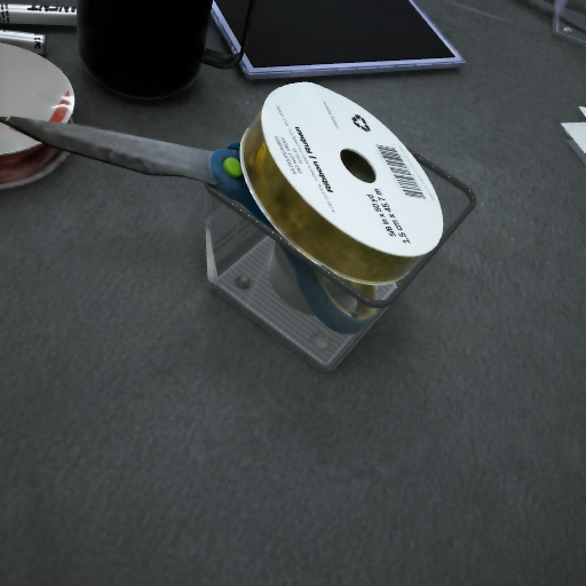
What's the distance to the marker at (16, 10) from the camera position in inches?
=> 17.0 inches.
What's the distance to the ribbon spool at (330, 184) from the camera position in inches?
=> 10.6 inches.
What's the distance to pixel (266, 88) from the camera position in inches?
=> 18.2 inches.
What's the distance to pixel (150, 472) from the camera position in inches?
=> 11.1 inches.
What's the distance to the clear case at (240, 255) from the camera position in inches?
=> 11.9 inches.
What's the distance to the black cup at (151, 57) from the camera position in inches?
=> 15.4 inches.
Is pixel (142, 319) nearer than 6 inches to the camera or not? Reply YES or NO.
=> NO.
